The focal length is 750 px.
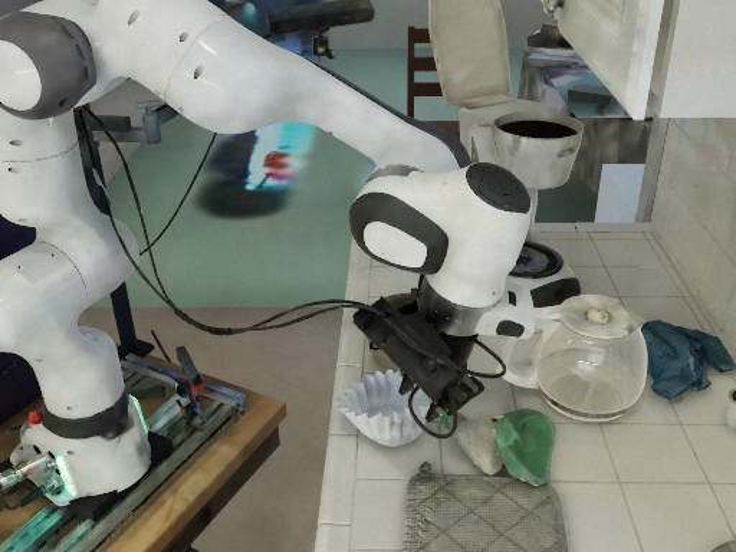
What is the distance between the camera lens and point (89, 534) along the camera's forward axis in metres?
1.068

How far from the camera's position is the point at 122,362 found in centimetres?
141.6

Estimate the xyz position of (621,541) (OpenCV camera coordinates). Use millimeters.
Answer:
(295, 308, 875)

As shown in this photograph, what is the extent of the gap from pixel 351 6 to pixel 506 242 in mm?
654

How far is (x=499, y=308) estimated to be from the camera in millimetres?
810

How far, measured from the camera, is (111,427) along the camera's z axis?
1.084m

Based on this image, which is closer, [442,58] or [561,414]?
[561,414]

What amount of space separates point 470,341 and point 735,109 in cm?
35.2

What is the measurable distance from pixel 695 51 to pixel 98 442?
907mm

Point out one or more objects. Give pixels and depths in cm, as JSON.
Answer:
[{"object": "glass coffee carafe", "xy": [581, 364], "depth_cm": 99.8}, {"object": "blue towel", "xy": [669, 345], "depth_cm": 114.8}]

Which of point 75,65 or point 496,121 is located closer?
point 75,65

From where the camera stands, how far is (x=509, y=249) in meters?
0.738

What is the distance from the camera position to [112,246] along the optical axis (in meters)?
1.002

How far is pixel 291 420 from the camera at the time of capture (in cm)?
244.3

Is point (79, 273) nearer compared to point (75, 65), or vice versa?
point (75, 65)

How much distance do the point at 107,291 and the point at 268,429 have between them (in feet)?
1.425

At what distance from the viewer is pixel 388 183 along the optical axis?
2.480 feet

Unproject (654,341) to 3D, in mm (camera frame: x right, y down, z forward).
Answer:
(435, 99, 1143)
